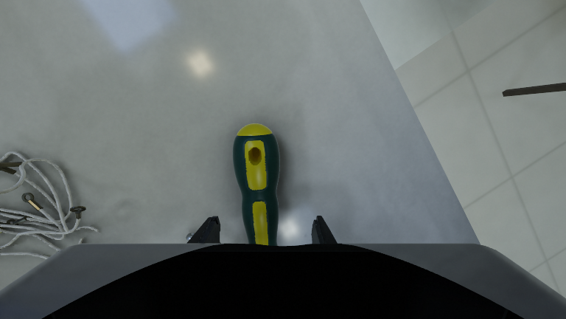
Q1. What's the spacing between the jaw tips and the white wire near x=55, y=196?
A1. About 14.8cm.

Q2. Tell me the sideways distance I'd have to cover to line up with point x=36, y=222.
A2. 16.3cm left.

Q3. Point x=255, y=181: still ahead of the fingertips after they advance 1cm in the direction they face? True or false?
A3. True.

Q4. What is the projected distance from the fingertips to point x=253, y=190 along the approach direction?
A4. About 2.2cm.

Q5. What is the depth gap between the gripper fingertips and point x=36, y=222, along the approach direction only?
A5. About 1.8cm.

